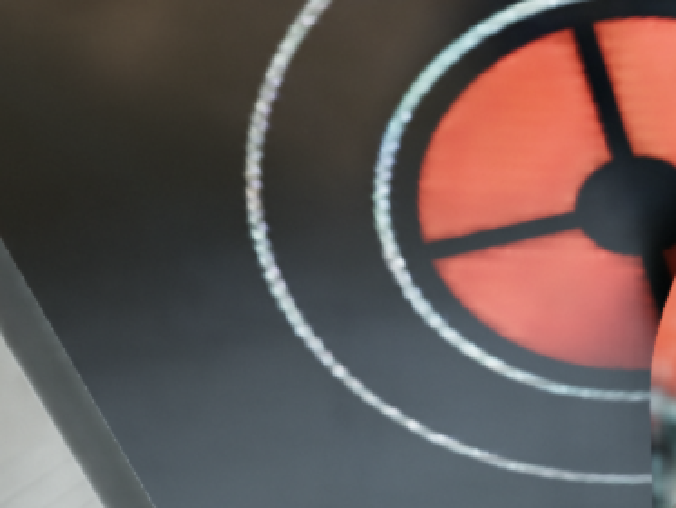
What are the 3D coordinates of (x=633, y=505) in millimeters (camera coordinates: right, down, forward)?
(39, 33, 237)

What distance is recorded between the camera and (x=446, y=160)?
0.20m

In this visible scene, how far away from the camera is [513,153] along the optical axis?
0.667 ft

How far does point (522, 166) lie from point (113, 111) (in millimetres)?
47

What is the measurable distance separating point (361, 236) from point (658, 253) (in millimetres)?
35

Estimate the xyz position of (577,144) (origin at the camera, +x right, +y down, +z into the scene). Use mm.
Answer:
(27, -12, 202)

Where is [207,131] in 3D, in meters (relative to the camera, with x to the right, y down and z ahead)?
(-0.015, -0.014, 0.205)

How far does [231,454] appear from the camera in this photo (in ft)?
0.78

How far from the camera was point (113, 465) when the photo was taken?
24.1 cm

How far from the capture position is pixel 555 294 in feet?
0.71

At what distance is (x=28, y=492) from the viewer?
0.823 feet

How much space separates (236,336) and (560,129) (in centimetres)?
5.0

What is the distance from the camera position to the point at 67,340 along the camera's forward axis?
0.745 ft

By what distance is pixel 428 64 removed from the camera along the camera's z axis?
19.7 cm

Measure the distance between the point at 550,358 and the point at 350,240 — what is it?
3.0cm

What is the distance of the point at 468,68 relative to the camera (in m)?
0.20

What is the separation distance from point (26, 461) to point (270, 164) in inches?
2.53
